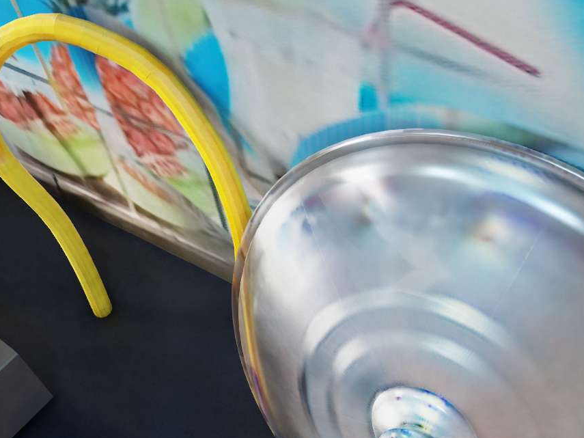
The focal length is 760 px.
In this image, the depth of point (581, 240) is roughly 359mm.
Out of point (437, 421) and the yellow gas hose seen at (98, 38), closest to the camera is point (437, 421).
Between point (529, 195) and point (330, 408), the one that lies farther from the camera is point (330, 408).
